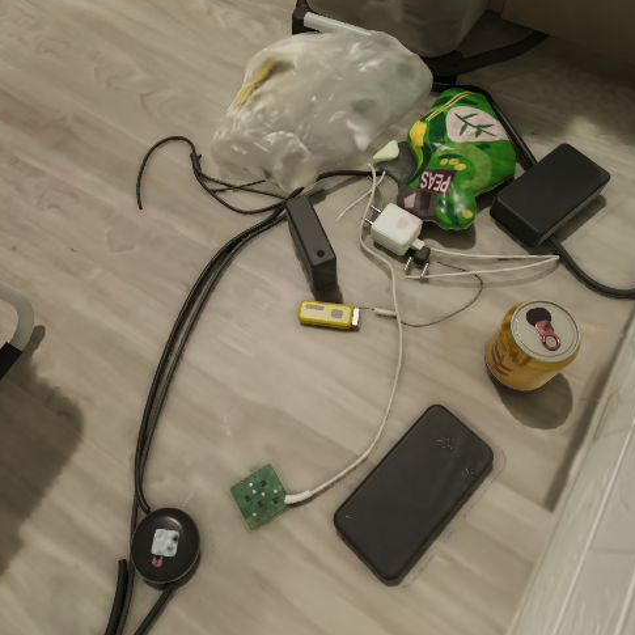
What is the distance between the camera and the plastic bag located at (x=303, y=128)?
61.1 centimeters
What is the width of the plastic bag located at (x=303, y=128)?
26.2 centimeters
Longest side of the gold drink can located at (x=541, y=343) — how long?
9.6 centimeters
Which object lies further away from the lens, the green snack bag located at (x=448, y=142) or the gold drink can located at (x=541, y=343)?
The green snack bag
